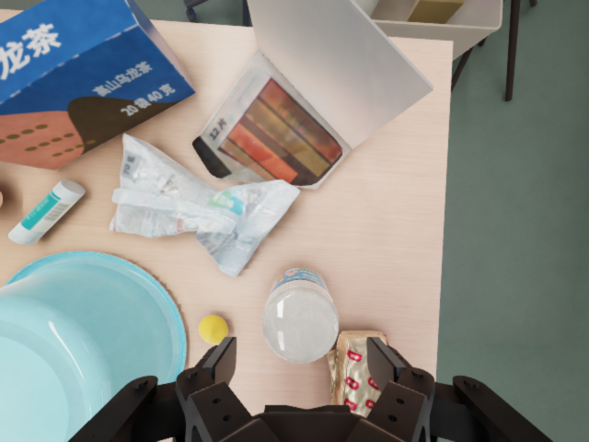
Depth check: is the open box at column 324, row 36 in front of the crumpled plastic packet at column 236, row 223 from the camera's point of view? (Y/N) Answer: Y
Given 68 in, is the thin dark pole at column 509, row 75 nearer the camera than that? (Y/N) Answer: Y
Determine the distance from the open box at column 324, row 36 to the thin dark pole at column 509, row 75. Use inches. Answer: about 51.0 in
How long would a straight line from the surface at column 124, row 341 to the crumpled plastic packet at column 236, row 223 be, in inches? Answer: about 6.4 in
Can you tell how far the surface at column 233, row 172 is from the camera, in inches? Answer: about 9.7 in
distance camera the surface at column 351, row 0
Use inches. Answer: about 4.3 in
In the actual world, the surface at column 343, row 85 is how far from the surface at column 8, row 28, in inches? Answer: about 10.2 in
